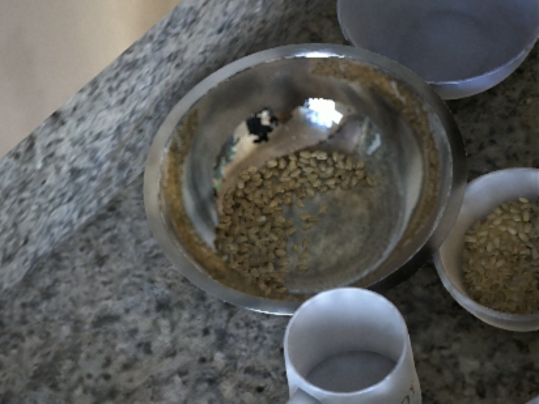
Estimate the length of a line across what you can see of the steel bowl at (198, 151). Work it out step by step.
Physical span ≈ 24.6 cm
Edges: (145, 211), (464, 141)
Span in pixels = sqrt((464 - 145)^2 + (211 - 141)^2) = 327 px
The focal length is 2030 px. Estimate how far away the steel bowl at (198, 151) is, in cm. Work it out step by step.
Depth = focal length * physical span / span in pixels = 2030 * 24.6 / 327 = 152.7 cm
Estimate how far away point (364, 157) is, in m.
1.609
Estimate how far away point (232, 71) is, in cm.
159.0
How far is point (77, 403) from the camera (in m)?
1.533
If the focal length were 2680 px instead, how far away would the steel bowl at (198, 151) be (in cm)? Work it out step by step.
Depth = focal length * physical span / span in pixels = 2680 * 24.6 / 327 = 201.6 cm
